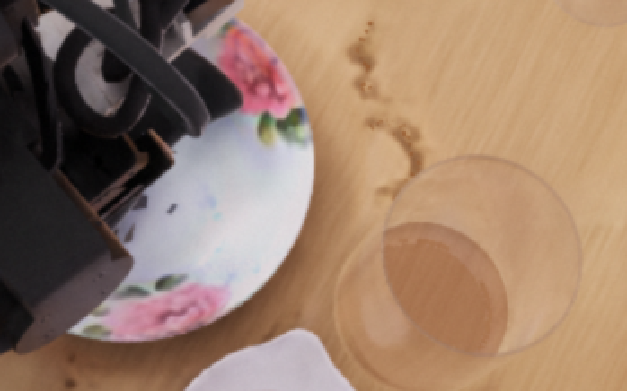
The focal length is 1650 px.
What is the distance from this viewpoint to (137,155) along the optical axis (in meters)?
0.71

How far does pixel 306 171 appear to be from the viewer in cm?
89.9

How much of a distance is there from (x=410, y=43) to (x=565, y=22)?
3.85 inches

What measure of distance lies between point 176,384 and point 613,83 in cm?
31.8

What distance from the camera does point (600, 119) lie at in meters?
0.98

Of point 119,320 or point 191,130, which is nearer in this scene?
point 191,130

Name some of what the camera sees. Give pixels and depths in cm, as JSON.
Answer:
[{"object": "open glass jar", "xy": [478, 304], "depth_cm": 93.3}]

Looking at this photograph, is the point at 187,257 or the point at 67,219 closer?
the point at 67,219

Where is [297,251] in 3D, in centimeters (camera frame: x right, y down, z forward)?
(-0.9, 3.2, 92.8)

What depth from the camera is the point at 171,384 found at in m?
0.90

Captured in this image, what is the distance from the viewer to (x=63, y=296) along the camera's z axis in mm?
610

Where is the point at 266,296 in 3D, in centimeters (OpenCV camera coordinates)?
(-2.6, 5.6, 91.9)

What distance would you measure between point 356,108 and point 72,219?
0.38m

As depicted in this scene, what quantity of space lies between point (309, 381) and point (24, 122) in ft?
1.05

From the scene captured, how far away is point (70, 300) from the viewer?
622 millimetres

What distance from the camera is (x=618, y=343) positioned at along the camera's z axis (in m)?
0.94

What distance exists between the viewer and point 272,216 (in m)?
0.90

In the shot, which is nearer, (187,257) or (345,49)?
(187,257)
